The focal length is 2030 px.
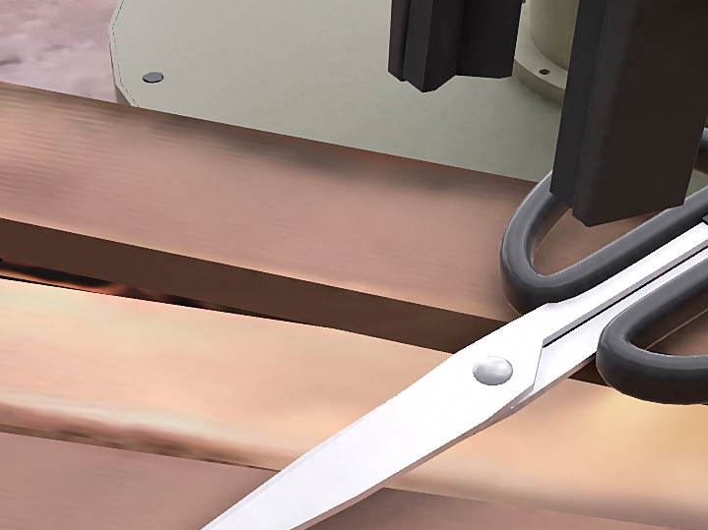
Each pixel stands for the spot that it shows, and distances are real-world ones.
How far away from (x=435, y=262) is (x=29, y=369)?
201mm

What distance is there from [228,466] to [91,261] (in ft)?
0.24

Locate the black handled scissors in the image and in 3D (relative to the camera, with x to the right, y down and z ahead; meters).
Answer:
[519, 363], at (0.034, 0.020, 0.419)

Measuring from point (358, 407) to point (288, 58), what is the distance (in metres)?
0.65

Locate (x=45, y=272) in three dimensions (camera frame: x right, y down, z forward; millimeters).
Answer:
(-101, 3, 669)

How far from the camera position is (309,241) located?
0.46m

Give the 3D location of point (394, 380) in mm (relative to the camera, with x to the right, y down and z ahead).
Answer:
(12, 35, 609)

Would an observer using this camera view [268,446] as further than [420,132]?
No

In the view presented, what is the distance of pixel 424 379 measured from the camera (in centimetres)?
41.7

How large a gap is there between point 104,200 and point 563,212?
0.353 feet

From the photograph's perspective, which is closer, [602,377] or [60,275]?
[602,377]

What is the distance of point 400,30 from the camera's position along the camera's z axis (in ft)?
1.32

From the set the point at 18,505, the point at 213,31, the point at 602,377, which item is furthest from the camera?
the point at 213,31

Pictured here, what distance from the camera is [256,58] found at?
122.2cm

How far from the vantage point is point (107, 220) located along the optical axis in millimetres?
470

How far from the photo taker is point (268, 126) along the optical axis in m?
1.16

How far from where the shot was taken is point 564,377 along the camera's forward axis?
1.377 ft

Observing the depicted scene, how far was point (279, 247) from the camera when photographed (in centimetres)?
46.2
